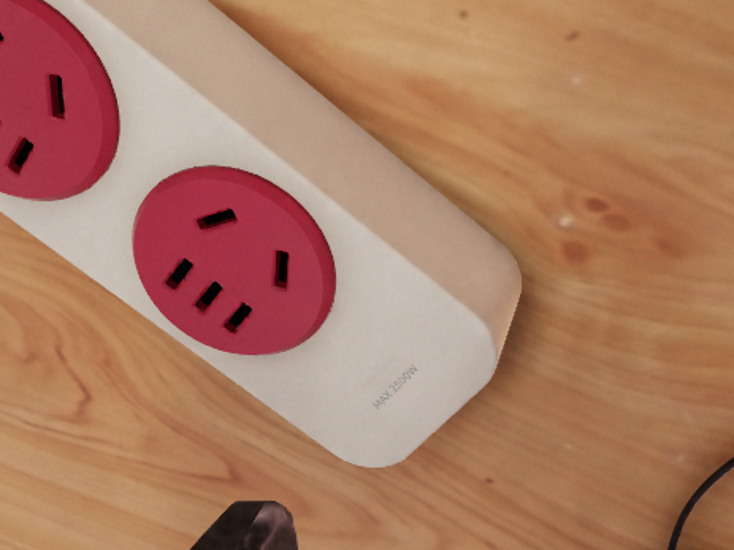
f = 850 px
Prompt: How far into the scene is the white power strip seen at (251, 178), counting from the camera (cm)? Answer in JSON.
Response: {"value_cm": 14.7}

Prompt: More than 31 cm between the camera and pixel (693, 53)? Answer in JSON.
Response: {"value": false}

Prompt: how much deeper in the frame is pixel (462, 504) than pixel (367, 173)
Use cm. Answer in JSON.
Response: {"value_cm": 5.2}

